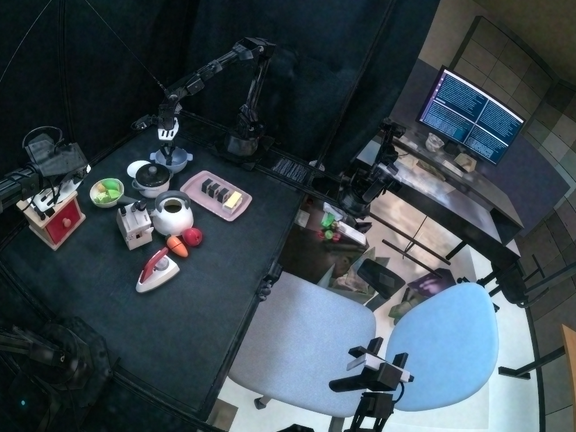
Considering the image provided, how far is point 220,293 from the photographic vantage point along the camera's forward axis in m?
0.642

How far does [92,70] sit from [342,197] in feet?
3.330

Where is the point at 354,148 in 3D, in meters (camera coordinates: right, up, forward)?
(0.295, 0.298, 1.110)

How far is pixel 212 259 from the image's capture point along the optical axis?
70.2 centimetres

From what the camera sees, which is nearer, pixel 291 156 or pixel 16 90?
pixel 16 90

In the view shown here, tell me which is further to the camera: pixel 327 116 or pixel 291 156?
pixel 291 156

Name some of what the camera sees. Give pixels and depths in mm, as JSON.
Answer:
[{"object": "orange carrot", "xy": [172, 241], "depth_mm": 655}, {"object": "white kitchenware", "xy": [175, 219], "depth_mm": 675}, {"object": "black-lidded cookware", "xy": [155, 175], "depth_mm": 743}]

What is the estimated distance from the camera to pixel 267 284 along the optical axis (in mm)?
677

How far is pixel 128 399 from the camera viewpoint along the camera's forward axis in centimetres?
39.1

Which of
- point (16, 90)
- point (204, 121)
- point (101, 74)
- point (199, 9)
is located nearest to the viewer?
point (16, 90)

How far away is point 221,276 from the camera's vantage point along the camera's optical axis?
0.675 meters

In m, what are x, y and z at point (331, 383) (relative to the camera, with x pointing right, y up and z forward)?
(0.075, -0.290, 0.390)

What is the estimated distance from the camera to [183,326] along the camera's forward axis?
1.807 ft

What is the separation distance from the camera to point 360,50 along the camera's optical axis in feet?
2.606

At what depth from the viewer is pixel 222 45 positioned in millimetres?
897

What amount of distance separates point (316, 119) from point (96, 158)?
2.860 feet

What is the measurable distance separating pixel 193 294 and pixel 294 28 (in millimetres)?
953

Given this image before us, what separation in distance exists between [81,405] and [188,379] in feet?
0.827
